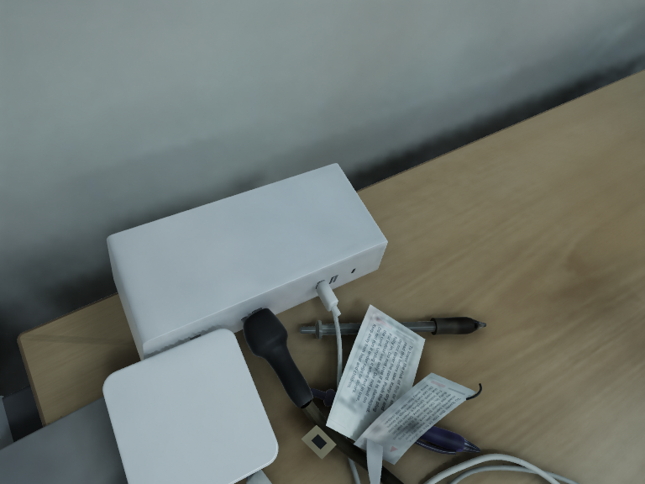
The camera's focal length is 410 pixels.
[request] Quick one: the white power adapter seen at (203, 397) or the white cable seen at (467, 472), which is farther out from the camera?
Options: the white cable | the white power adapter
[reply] the white cable
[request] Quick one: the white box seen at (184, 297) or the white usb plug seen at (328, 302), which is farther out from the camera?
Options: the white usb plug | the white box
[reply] the white usb plug
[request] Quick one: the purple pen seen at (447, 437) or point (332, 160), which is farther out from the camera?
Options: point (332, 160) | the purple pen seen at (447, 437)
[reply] point (332, 160)
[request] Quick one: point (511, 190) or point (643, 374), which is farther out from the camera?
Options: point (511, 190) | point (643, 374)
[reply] point (511, 190)
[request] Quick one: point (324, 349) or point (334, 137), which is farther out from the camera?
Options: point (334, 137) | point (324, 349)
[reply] point (334, 137)
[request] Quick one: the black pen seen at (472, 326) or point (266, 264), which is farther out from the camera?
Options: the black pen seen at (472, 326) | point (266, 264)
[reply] the black pen seen at (472, 326)
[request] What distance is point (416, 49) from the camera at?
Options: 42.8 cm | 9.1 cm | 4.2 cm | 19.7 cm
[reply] 42.8 cm
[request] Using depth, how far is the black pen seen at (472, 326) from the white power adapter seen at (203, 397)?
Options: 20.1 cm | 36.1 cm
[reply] 20.1 cm
